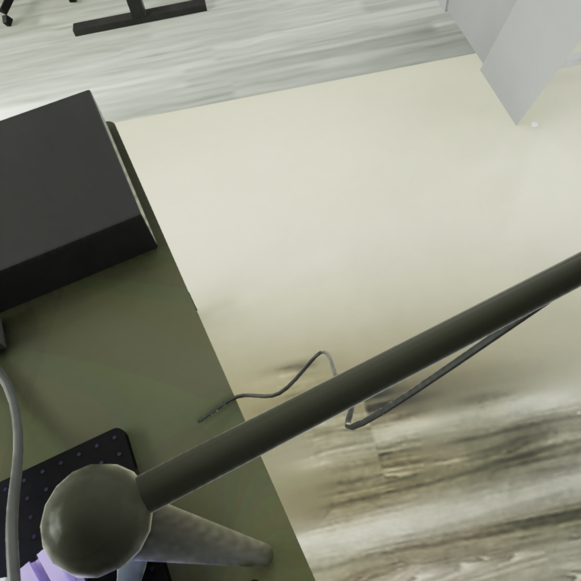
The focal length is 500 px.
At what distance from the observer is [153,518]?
8.29 inches

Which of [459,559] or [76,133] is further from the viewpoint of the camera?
[459,559]

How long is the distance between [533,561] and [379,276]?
2.921ft

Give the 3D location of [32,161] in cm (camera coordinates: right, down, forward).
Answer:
(-45.3, -22.6, 88.2)

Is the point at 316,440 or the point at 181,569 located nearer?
the point at 181,569

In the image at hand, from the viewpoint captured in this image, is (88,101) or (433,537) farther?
(433,537)

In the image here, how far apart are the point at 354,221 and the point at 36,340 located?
1.24m

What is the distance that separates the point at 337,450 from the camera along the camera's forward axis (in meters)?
1.39

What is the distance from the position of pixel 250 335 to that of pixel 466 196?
0.93 meters

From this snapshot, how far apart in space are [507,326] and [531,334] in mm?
1364

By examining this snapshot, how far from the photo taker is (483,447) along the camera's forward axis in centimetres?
136.2

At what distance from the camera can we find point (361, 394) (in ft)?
0.69

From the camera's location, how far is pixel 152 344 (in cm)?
77.9

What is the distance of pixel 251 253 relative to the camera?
1.77 meters

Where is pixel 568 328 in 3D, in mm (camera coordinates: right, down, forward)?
(842, 116, 1519)

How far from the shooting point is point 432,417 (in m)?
1.42

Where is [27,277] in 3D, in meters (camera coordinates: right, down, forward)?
(-0.417, -0.021, 0.795)

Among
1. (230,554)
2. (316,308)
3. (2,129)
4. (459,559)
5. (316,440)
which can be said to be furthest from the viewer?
(316,308)

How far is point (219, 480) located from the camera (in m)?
0.67

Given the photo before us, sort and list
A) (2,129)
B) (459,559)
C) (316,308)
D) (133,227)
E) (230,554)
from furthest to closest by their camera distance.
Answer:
(316,308) > (459,559) > (2,129) > (133,227) > (230,554)

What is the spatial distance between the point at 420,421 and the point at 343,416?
8.45 inches

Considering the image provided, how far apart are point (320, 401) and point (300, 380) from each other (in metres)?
1.32

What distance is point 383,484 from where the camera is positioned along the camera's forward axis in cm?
133.6
